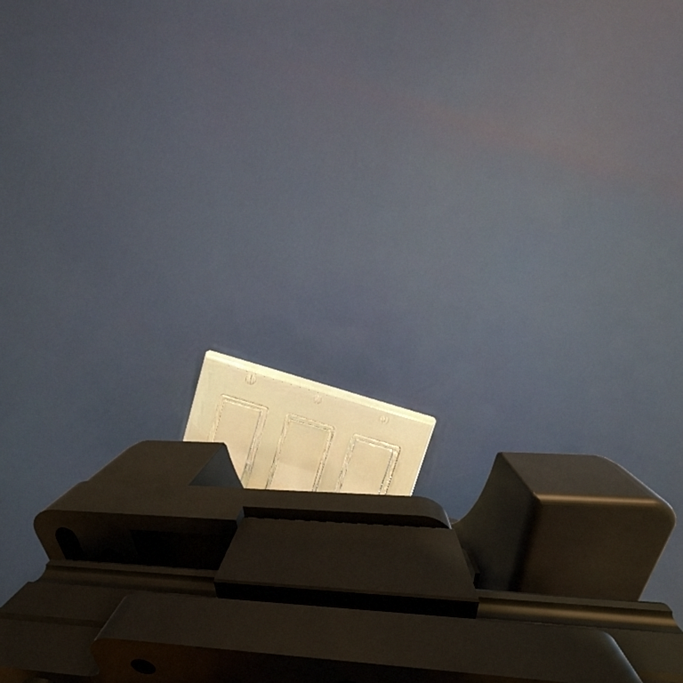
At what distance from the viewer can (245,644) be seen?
0.023m

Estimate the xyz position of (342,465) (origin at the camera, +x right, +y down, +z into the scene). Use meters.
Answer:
(0.001, 0.084, 0.174)

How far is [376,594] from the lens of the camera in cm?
2.8

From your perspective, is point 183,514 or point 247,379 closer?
point 183,514

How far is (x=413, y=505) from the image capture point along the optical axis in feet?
0.117

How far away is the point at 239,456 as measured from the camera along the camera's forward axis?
0.173 meters

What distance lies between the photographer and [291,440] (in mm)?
172

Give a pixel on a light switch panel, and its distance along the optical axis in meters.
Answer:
(362, 412), 0.171 meters

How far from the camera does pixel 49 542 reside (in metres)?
0.039

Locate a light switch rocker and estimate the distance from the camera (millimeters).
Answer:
(371, 473), 172 millimeters

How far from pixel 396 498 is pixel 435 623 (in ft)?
0.044

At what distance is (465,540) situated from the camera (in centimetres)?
6.1

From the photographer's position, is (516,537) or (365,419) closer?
(516,537)

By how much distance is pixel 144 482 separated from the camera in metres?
0.042

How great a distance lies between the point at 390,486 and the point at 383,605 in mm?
165

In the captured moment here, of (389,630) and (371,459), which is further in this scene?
(371,459)

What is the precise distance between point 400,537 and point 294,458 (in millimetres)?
155

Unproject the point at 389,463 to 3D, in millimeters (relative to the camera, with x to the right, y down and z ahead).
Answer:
(32, 82, 172)
